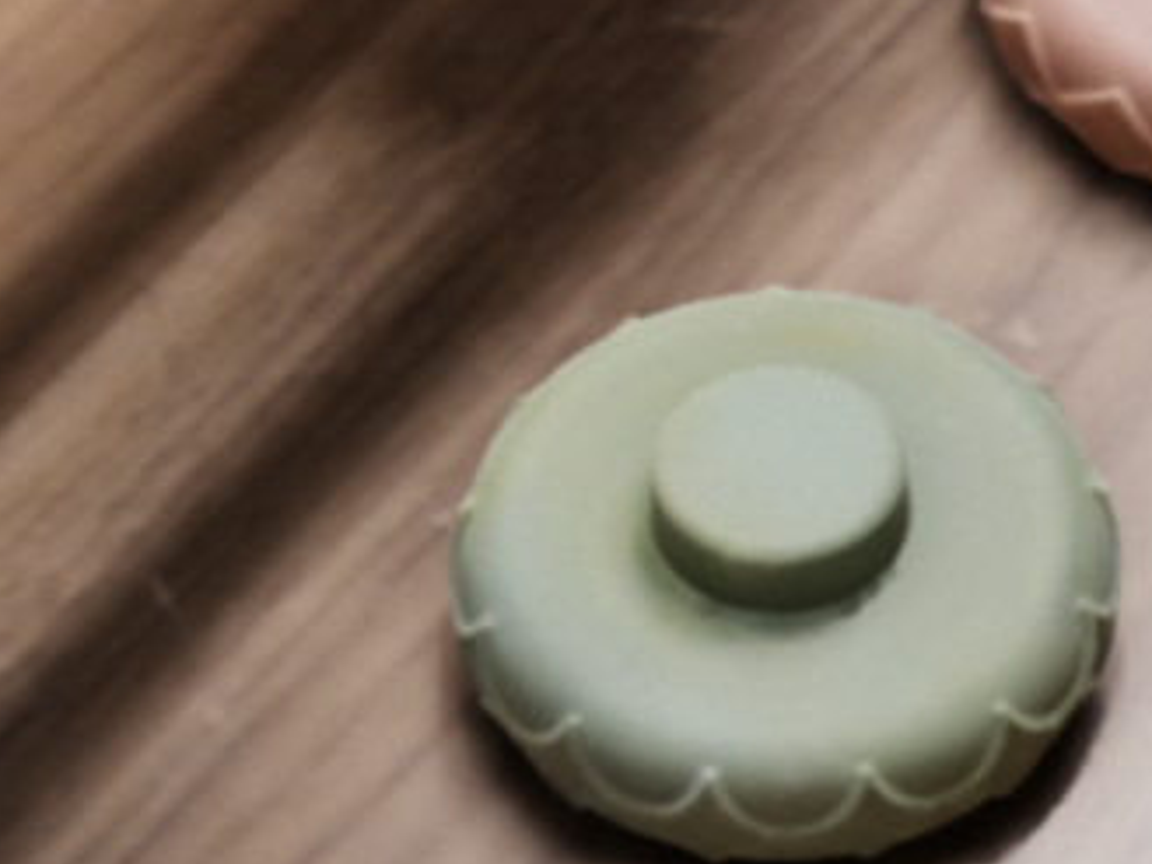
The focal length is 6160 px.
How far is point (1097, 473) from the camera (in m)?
0.61
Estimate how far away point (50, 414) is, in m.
0.65
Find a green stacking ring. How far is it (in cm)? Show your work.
Position in the image: (943, 585)
Opposite edges: (448, 573), (1119, 573)
Apparent size = 1119 - 448 = 671 px
Actual size ≈ 6.5 cm
Depth = focal length × actual size / apparent size = 6160 × 6.5 / 671 = 59.7 cm
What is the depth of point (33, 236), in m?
0.66
